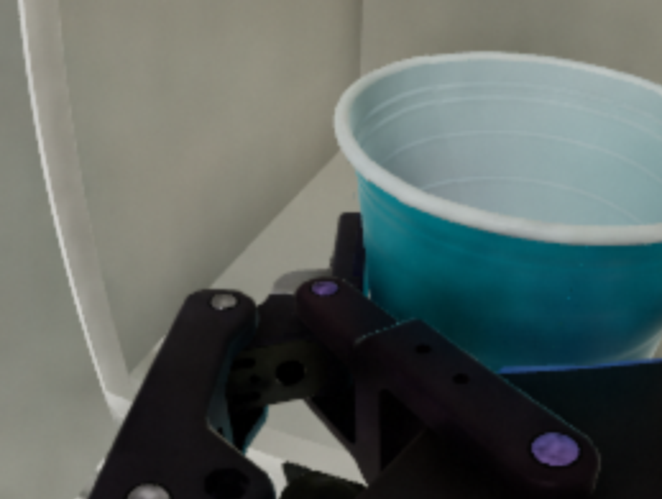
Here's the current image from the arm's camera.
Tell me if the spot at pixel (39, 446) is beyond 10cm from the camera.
Yes.
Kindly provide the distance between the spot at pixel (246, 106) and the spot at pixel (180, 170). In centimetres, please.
6cm.
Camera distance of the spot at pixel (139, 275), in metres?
0.27m.
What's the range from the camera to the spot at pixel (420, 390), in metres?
0.09m.
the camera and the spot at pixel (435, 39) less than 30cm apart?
No.
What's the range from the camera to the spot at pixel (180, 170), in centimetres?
28cm.
